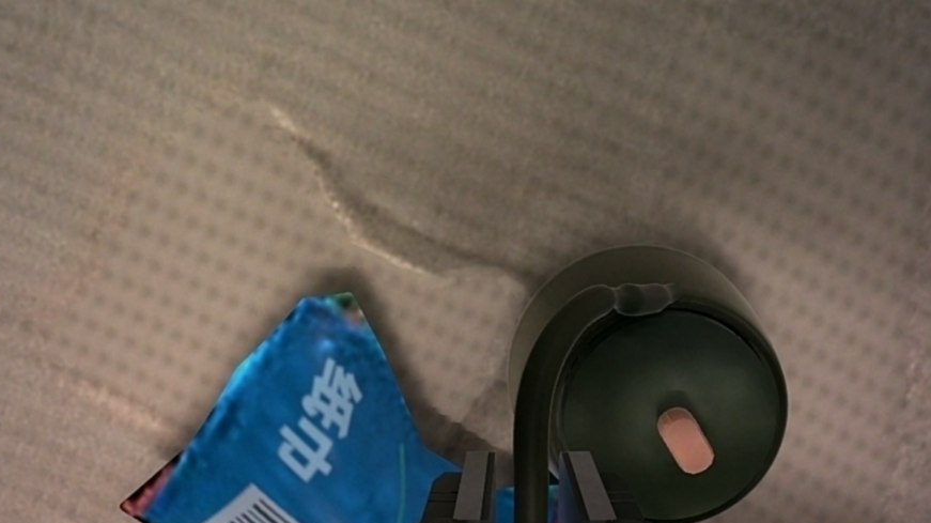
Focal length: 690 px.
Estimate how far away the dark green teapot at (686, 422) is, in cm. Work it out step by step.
Physical size ~ 6.6 cm
Edge pixels: (593, 341), (751, 479)
Size in pixels = sqrt((751 - 593)**2 + (479 - 341)**2) = 210 px
Distance = focal length * physical size / size in pixels = 690 * 6.6 / 210 = 21.7 cm
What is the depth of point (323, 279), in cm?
26.8
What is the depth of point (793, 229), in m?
0.265
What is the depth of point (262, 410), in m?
0.240
